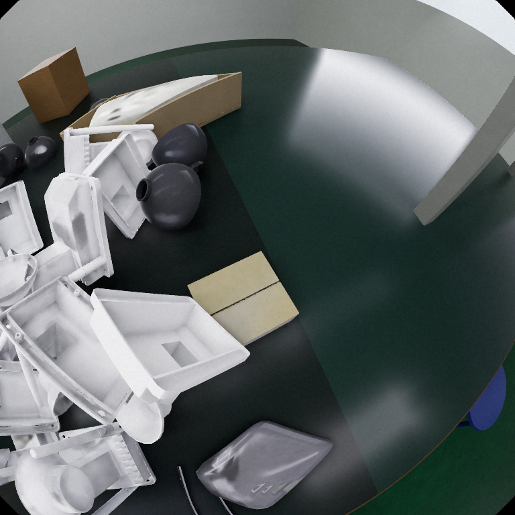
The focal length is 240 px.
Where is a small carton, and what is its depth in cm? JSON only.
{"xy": [66, 74], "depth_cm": 43.5}
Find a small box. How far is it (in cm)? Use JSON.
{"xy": [241, 285], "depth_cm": 28.0}
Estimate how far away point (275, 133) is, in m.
0.481
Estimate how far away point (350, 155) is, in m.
0.469
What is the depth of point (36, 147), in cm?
37.9
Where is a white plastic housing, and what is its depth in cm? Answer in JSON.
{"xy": [177, 337], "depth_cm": 24.4}
